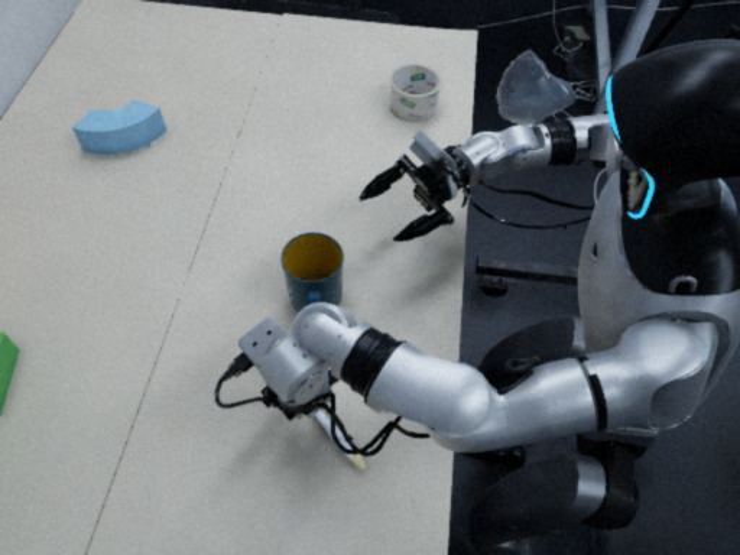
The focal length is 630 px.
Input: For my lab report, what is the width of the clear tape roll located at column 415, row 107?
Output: about 87 mm
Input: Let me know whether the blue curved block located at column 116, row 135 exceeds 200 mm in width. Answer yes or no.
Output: no
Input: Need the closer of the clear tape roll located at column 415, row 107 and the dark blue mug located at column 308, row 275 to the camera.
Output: the dark blue mug
